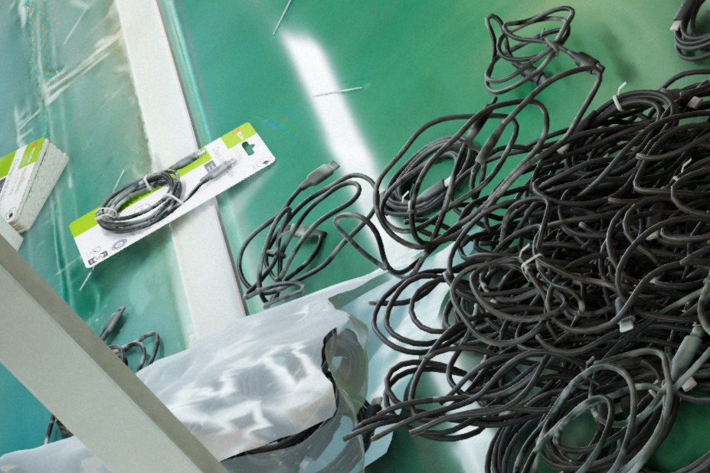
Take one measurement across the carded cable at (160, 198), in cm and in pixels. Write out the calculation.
True size ~ 18.2 cm
Edge pixels: (80, 252), (258, 134)
Apparent size = sqrt((258 - 80)**2 + (252 - 134)**2) = 214 px
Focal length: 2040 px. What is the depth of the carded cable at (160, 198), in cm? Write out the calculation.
Depth = focal length * true size / apparent size = 2040 * 18.2 / 214 = 173.5 cm
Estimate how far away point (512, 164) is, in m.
1.45
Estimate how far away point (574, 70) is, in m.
1.29
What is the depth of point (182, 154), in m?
1.79
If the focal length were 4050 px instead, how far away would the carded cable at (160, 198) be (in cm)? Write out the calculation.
Depth = focal length * true size / apparent size = 4050 * 18.2 / 214 = 344.4 cm
